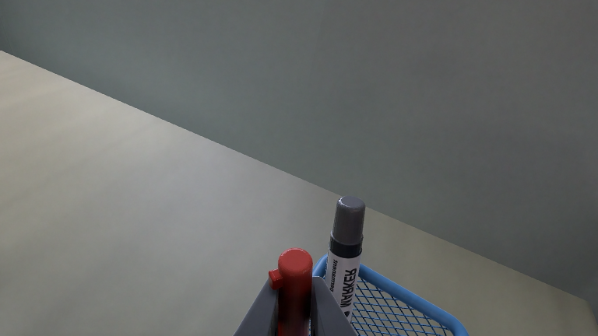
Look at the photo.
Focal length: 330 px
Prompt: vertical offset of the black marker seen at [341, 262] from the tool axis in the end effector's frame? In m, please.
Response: 0.021 m down

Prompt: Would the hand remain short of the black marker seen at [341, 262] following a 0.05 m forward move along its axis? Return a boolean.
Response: False

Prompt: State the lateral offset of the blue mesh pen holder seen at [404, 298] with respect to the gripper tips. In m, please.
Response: 0.053 m to the right

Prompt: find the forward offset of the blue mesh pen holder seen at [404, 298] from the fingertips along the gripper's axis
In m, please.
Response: Around 0.037 m

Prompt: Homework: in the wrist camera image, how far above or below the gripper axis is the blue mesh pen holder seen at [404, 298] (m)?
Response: 0.044 m down

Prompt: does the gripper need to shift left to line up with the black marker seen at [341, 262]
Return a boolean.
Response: False

